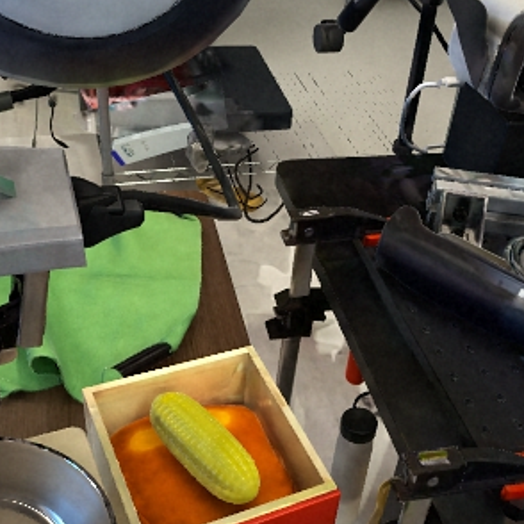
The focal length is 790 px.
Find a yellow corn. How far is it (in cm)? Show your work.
Location: (227, 480)
Edge pixels: (185, 467), (225, 428)
Apparent size = sqrt((225 - 185)^2 + (467 - 428)^2) = 56 px
True size ≈ 3.2 cm
Distance from the camera = focal length * true size / apparent size = 790 * 3.2 / 56 = 45.1 cm
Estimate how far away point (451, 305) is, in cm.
60.9
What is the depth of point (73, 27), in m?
0.169
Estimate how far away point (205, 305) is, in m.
0.687
